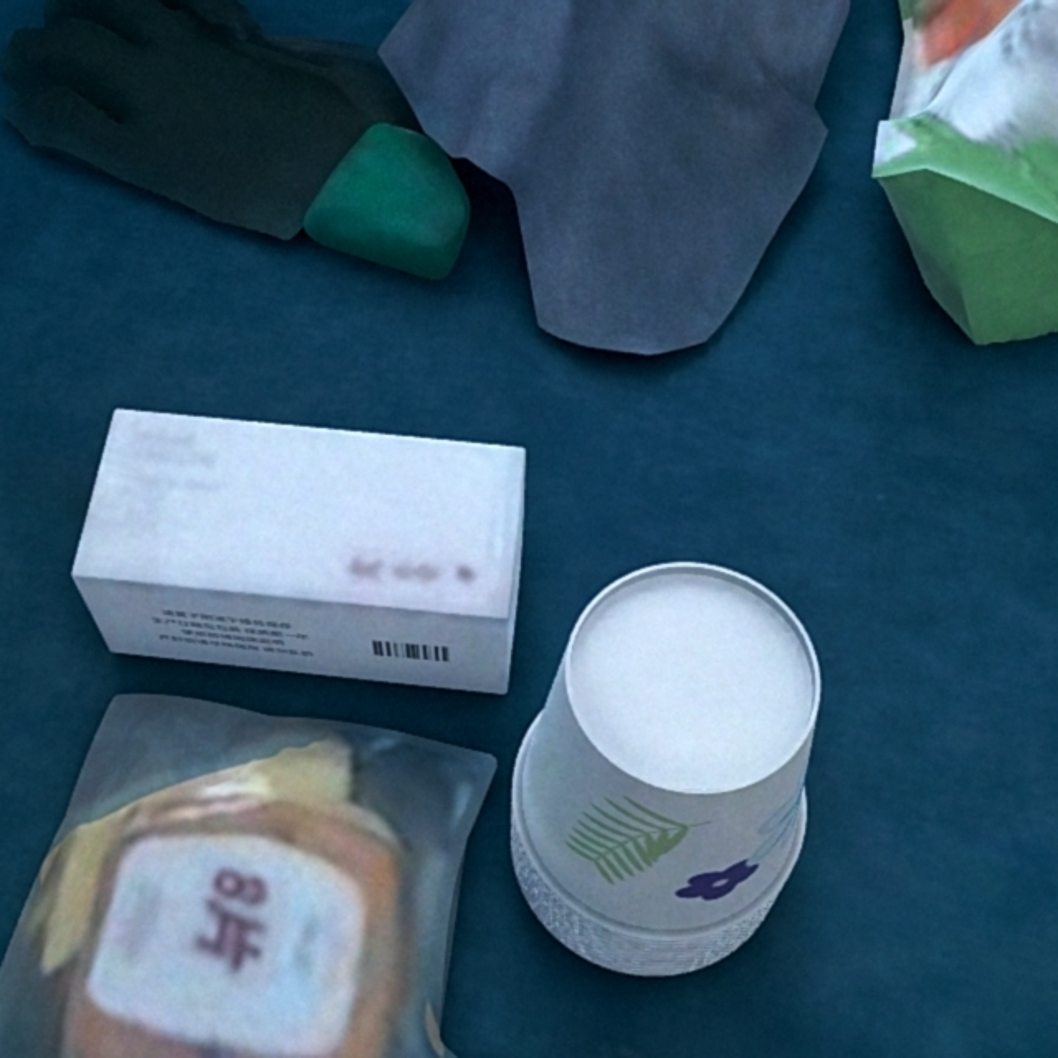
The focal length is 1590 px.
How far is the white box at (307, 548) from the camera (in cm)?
47.8
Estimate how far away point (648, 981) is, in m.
0.456
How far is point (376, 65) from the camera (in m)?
0.622
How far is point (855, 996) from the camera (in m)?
0.449
